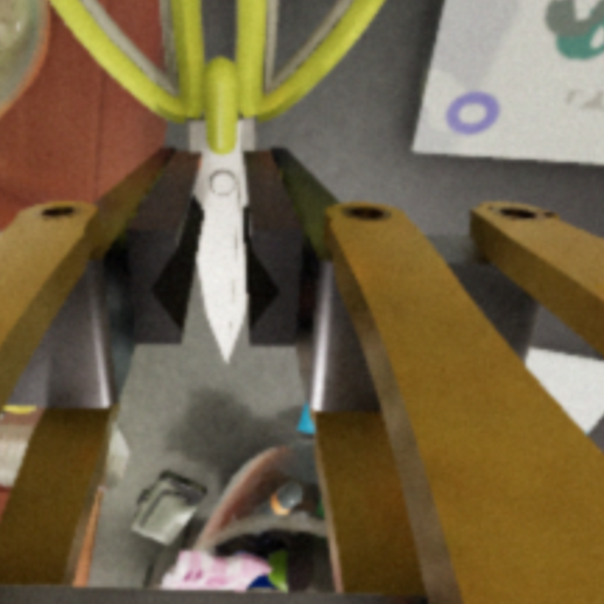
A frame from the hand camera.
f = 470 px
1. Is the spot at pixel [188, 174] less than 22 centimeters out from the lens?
Yes.
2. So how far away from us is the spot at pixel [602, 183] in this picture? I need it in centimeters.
22.8 centimeters.
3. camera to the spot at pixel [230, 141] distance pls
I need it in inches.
4.7 inches.
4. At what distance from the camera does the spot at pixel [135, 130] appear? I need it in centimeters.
21.5 centimeters.
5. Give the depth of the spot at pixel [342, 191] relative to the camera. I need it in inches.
9.2 inches.
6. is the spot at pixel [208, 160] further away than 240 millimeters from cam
No.
